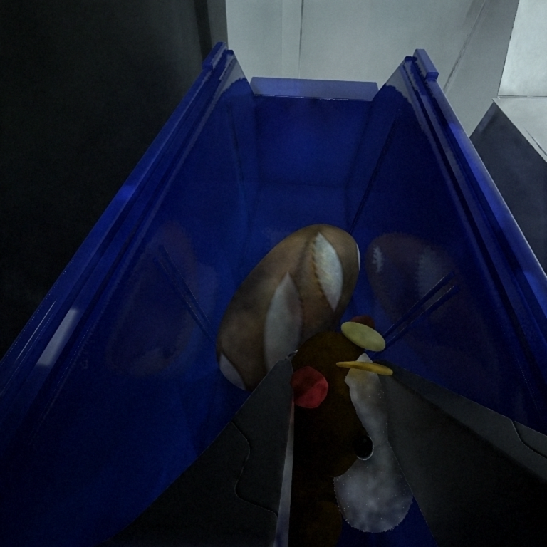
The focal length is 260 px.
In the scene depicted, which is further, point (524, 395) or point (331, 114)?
point (331, 114)

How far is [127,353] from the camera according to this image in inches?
3.36

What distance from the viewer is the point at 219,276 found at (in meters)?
0.18

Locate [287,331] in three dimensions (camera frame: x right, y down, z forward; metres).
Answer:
(0.007, 0.029, 0.132)

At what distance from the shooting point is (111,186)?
14.1 cm

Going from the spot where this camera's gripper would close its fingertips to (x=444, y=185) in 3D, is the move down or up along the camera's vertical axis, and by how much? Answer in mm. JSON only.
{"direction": "up", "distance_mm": 67}

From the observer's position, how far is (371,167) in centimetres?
20.8

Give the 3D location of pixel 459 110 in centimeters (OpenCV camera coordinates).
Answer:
(59.2, -51.9, 83.4)

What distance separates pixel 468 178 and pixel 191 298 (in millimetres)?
130

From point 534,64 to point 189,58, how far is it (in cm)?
22.5

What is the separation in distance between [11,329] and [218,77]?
16.3 cm

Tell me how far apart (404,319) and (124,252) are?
4.69 inches

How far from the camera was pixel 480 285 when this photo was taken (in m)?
0.08

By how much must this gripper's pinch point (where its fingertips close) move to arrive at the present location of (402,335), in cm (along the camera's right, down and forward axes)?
(4.4, -0.3, 4.1)

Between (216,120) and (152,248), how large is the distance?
97 mm

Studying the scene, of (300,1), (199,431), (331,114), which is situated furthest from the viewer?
(300,1)

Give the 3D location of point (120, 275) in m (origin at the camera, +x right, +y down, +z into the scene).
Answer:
(-0.047, 0.001, 0.081)

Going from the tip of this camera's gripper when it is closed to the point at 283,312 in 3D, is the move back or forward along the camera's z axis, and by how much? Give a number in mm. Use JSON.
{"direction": "forward", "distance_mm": 55}

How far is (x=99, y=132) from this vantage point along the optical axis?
0.417ft

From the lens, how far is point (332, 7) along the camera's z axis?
65.3 cm

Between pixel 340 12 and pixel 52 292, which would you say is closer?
pixel 52 292

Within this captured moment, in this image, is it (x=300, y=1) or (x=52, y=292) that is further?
(x=300, y=1)

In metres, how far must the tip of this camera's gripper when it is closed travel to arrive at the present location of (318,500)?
0.03

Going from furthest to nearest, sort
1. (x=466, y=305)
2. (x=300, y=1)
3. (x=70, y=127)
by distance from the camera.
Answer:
1. (x=300, y=1)
2. (x=70, y=127)
3. (x=466, y=305)

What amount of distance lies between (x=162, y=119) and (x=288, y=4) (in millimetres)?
737

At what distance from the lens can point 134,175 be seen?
0.319 ft

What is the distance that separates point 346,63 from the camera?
2.449ft
